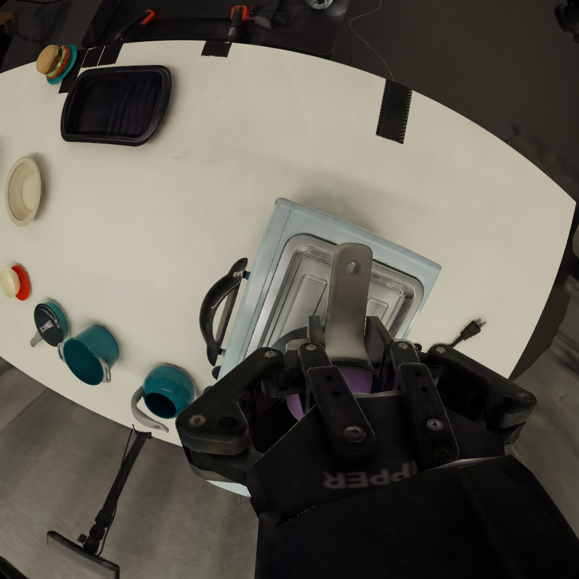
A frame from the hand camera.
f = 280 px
Operator: in the picture how much farther away the beige bowl at 20,189 is than the spot at 466,408
[cm] Number only.
Robot: 30.6
Operator: How far back from the lens is the light blue toaster oven at 288,220? [cm] Number only.
Robot: 24.4
Operator: Who's farther from the camera here, the spot at 325,60 or the teal pot at 102,348?
Robot: teal pot at 102,348
Operator: Give me the depth of the teal kettle at 170,389. [cm] Number only.
Robot: 48.5
Operator: Based on this photo, what's the distance between the teal pot at 102,348 and the black ridged baking tray at 87,110? [cm] Number only.
Robot: 48.5
Operator: depth check: the black ridged baking tray at 87,110 vs the spot at 283,299, which is farther
Robot: black ridged baking tray at 87,110
